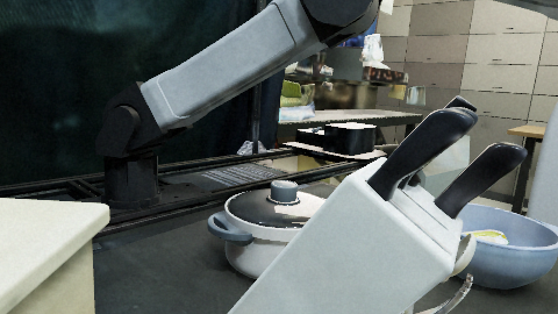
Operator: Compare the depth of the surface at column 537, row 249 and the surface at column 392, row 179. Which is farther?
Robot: surface at column 537, row 249
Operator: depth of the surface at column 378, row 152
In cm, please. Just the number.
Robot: 86.8
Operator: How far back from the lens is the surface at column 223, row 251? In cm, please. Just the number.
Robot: 38.3
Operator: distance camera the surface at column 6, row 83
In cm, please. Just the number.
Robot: 53.4
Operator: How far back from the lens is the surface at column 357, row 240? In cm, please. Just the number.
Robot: 18.4
